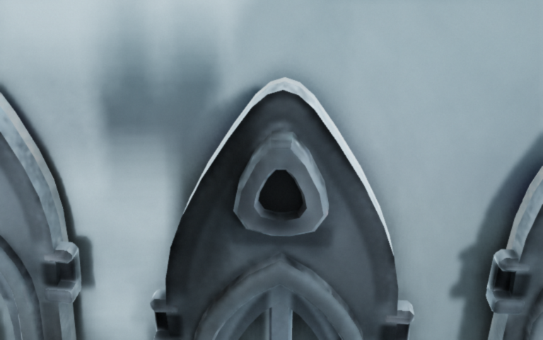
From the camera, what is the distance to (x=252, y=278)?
7.7cm

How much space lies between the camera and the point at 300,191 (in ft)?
0.23

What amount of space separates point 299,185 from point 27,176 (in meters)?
0.04

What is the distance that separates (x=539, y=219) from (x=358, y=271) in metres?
0.03

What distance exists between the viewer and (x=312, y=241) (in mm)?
76

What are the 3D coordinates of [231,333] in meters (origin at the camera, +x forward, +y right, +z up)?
(0.083, -0.006, -0.023)

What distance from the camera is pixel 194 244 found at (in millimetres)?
78

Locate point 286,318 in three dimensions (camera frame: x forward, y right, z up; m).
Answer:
(0.081, 0.002, -0.020)

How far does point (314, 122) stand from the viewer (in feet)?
0.23

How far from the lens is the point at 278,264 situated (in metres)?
0.08

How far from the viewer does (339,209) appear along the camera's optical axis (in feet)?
0.24

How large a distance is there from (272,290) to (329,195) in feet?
0.05

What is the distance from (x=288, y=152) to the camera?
0.07 metres

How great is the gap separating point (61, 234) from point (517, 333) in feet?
0.23

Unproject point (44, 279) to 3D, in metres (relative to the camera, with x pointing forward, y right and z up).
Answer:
(0.089, -0.033, -0.016)

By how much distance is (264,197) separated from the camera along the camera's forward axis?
7.2 cm
